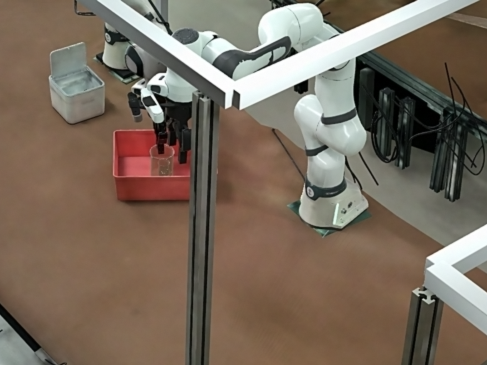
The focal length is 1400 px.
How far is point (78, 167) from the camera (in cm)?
447.1
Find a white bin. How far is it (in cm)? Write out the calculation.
Location: (71, 69)
Edges: (64, 47), (86, 120)
Size in the image = √((86 − 64)² + (120 − 47)²) = 76 px
Actual size ≈ 24.9 cm
Depth = focal length × actual size / size in the image = 1400 × 24.9 / 76 = 458.7 cm
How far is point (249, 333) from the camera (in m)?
3.925
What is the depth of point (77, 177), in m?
4.434
